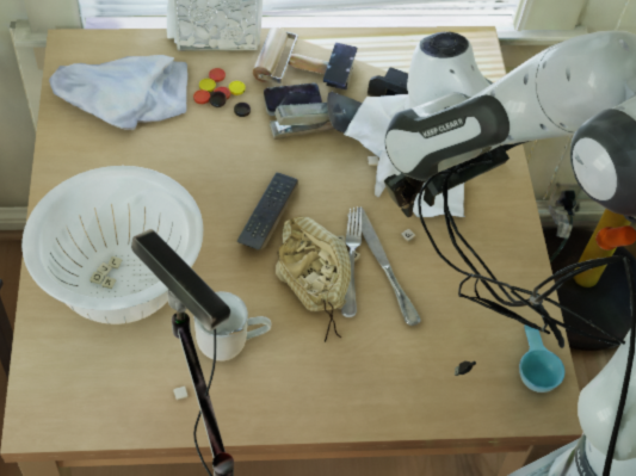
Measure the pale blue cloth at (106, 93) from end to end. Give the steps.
True size ≈ 24.0 cm
Edge pixels: (57, 96), (186, 90)
Size in pixels = √((186 - 57)² + (96 - 90)²) = 129 px
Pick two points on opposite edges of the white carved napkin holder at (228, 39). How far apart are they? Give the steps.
True size ≈ 15.7 cm
Edge pixels: (175, 25), (257, 25)
Size in pixels = 257 - 175 = 82 px
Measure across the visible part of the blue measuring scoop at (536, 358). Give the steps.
True size ≈ 5.6 cm
Edge pixels: (519, 372), (547, 350)
Size in pixels = √((547 - 519)² + (372 - 350)²) = 36 px
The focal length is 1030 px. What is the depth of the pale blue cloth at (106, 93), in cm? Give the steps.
Distance from the camera = focal length · true size / size in pixels = 1030 · 24.0 / 129 = 191.6 cm
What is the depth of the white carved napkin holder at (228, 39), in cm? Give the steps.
Distance from the camera = focal length · true size / size in pixels = 1030 · 15.7 / 82 = 197.2 cm
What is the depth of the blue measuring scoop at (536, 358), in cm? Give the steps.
Distance from the camera = focal length · true size / size in pixels = 1030 · 5.6 / 36 = 160.2 cm
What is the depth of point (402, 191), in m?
1.670
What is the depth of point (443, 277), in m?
1.766
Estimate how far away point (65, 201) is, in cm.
165.0
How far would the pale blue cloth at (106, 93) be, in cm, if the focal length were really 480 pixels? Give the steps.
Distance from the camera = focal length · true size / size in pixels = 480 · 24.0 / 129 = 89.3 cm
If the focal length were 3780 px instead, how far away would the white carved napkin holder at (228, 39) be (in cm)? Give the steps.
Distance from the camera = focal length · true size / size in pixels = 3780 · 15.7 / 82 = 723.7 cm
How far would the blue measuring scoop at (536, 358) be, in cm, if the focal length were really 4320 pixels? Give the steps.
Distance from the camera = focal length · true size / size in pixels = 4320 · 5.6 / 36 = 672.0 cm
